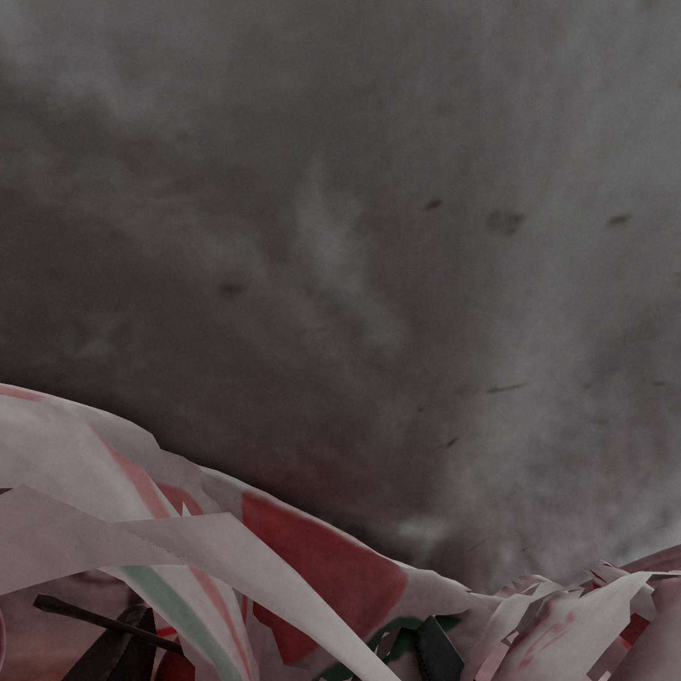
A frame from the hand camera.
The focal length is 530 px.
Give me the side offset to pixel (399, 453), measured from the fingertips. 27 millimetres right.
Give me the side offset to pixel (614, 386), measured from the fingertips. 78 millimetres right.
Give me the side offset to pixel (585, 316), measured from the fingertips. 61 millimetres right.
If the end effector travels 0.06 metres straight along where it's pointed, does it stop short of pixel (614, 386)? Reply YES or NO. NO.
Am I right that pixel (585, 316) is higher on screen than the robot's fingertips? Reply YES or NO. YES.
